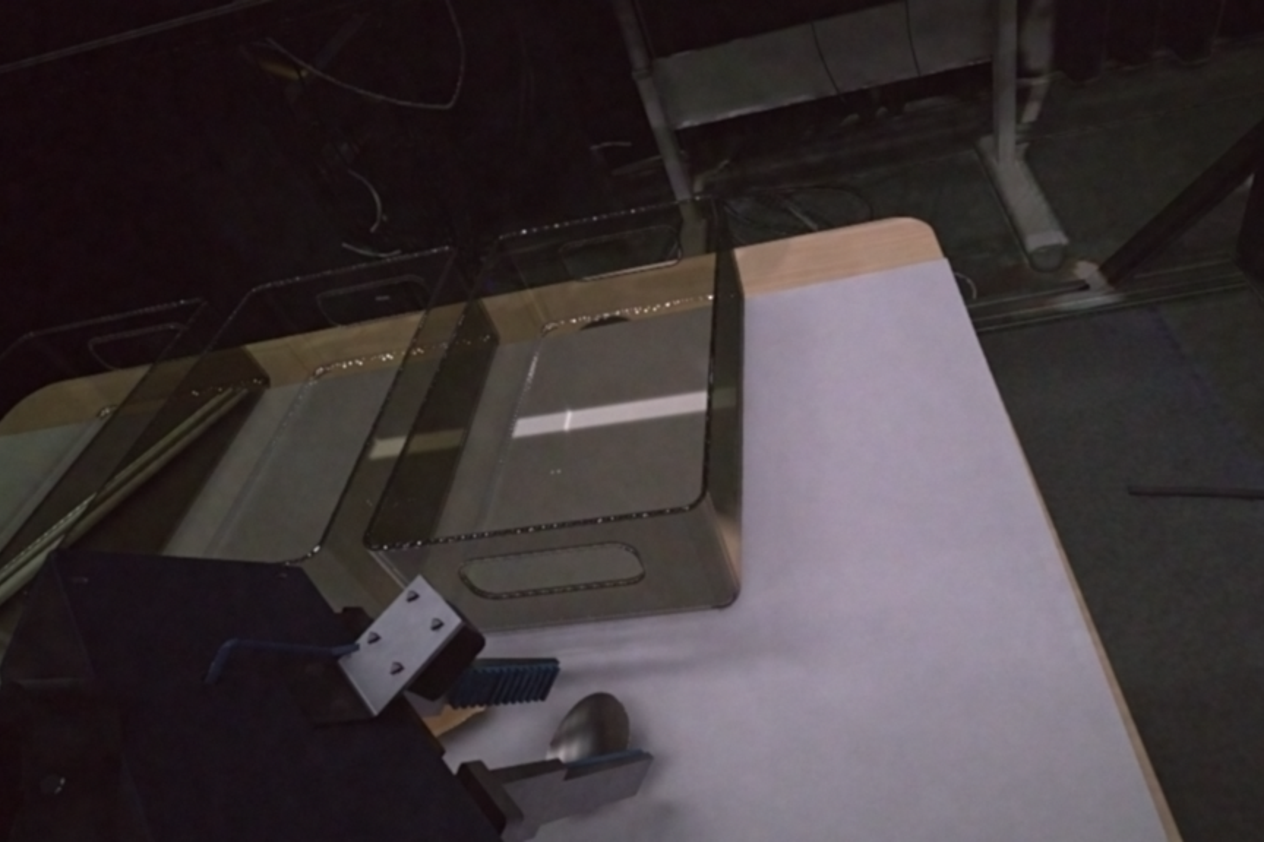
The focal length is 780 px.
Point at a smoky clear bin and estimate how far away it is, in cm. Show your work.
Location: (520, 505)
Edges: (416, 414), (743, 414)
Size in the image = 743 − 416 = 327 px
True size ≈ 16.8 cm
Distance = focal length × true size / size in the image = 780 × 16.8 / 327 = 40.1 cm
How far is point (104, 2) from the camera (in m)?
1.139
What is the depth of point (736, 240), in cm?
176.2
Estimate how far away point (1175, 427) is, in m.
1.135
